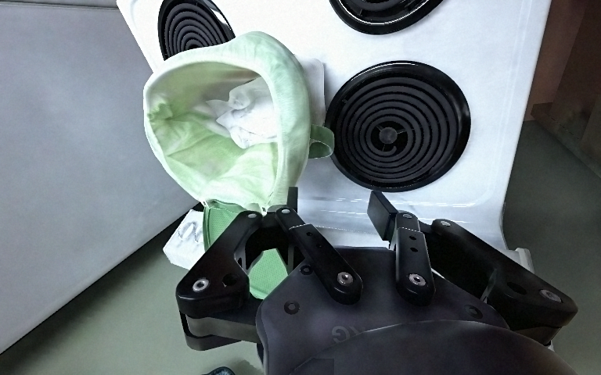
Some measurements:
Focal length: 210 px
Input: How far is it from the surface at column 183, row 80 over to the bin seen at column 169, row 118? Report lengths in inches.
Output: roughly 3.0 inches
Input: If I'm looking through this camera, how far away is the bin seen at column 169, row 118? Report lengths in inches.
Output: The camera is 13.7 inches from the bin seen at column 169, row 118.
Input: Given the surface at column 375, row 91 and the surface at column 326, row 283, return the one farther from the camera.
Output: The surface at column 375, row 91 is more distant.
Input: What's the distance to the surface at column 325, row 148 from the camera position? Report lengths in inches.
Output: Roughly 13.8 inches from the viewpoint.
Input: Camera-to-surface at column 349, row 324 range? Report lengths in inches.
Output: Close to 2.5 inches.
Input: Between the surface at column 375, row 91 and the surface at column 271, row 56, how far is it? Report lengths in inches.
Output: Close to 8.7 inches.
